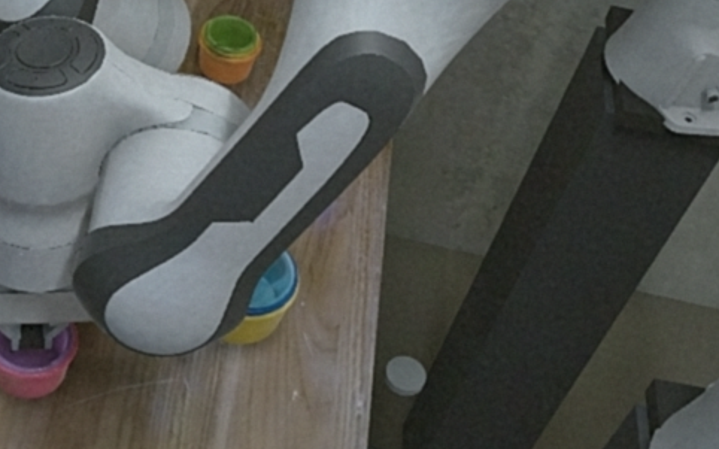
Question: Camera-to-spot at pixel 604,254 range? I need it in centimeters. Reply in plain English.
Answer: Looks like 149.1 centimetres.

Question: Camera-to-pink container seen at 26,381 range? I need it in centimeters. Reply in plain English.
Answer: Looks like 92.1 centimetres.

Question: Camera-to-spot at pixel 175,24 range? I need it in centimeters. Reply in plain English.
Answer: Looks like 94.8 centimetres.

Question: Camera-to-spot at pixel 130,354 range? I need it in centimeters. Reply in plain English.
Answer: Looks like 99.7 centimetres.

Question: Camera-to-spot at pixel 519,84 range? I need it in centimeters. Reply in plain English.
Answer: Looks like 202.9 centimetres.

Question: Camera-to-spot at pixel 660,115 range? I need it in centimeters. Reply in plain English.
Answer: Looks like 130.6 centimetres.

